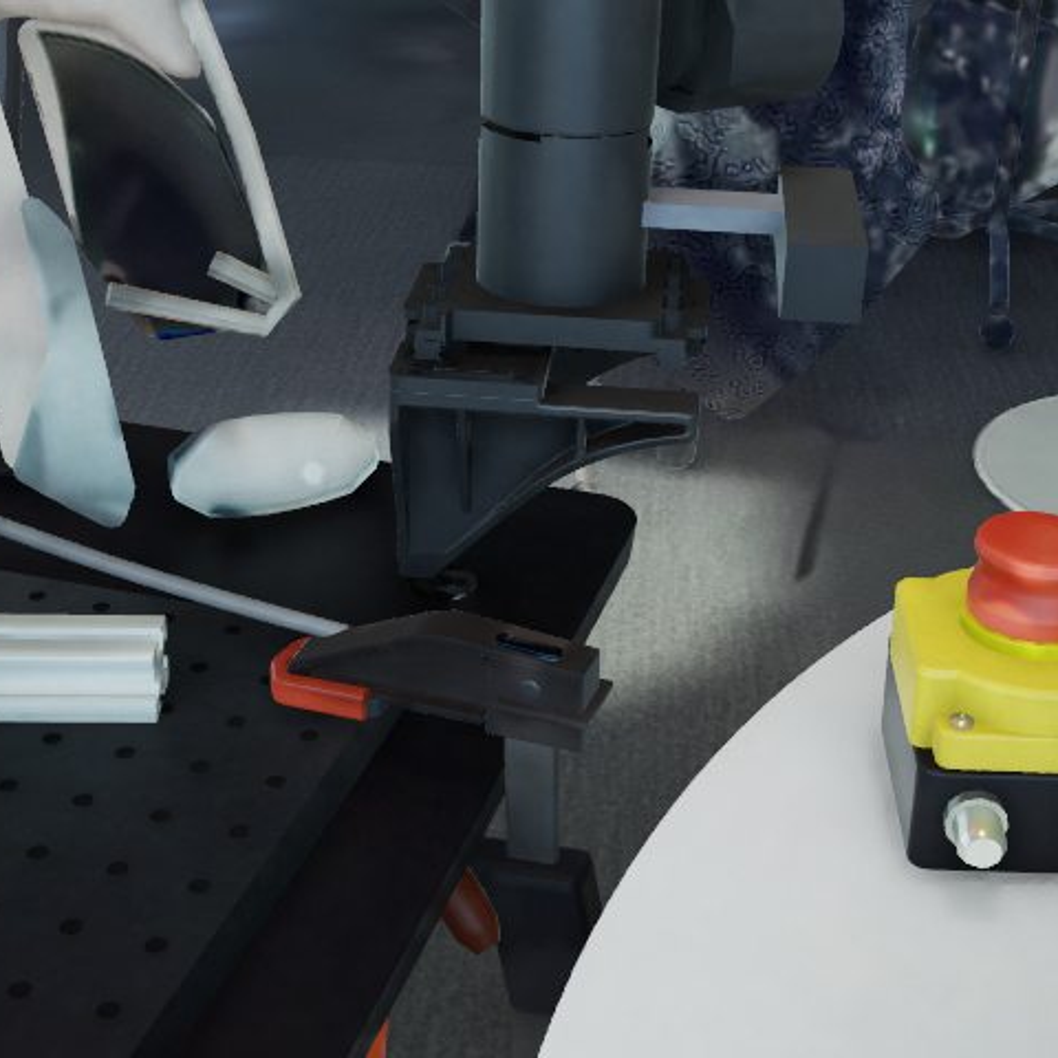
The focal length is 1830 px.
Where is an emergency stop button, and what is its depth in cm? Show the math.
Location: (1008, 785)
Edge pixels: (1020, 872), (1032, 511)
Span in pixels = sqrt((1032 - 1020)^2 + (872 - 511)^2) = 361 px
True span ≈ 10.5 cm
Depth = focal length * true span / span in pixels = 1830 * 10.5 / 361 = 53.2 cm
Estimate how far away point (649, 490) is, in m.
2.657
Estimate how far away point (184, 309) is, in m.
0.643
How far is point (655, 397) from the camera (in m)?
0.592
